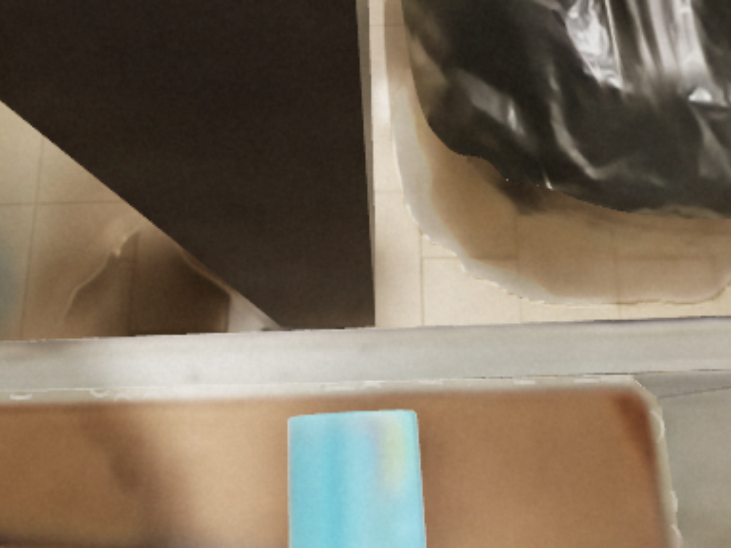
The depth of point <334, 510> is 8 cm.
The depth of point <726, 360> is 11 cm.
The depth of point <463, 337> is 11 cm.
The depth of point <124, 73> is 21 cm.
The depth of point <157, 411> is 11 cm.
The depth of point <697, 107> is 49 cm.
